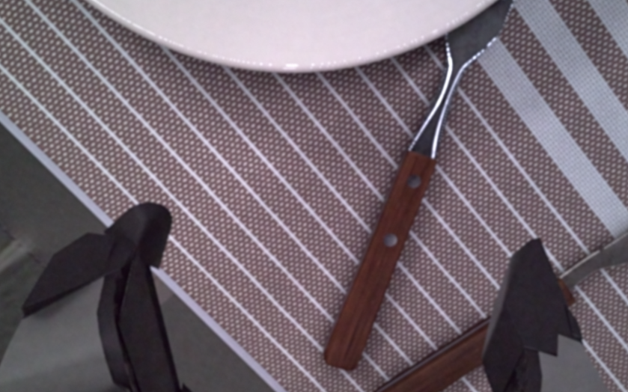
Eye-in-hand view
* **estimated depth of point (543, 232) (cm):** 26
* **Euclidean distance point (178, 198) to the fork at (400, 211) (cm):** 9
* **point (378, 363) distance from viewpoint (cm):** 28
* **3D dist point (251, 256) to the table knife at (462, 353) (cm):** 10
* **distance from camera to point (411, 367) (cm):** 27
